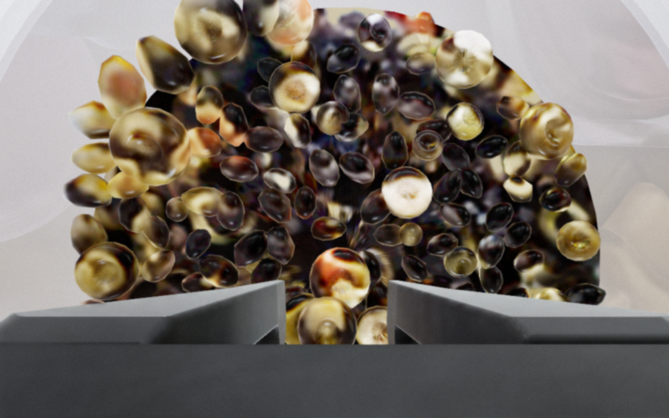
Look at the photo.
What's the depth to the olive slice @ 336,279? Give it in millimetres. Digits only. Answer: 131
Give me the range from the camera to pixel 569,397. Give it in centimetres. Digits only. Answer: 3.5
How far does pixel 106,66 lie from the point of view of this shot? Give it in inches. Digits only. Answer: 4.9
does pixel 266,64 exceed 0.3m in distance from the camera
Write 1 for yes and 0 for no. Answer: 0
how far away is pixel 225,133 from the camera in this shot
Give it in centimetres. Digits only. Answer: 13.8
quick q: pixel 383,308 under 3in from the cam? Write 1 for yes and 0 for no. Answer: 0
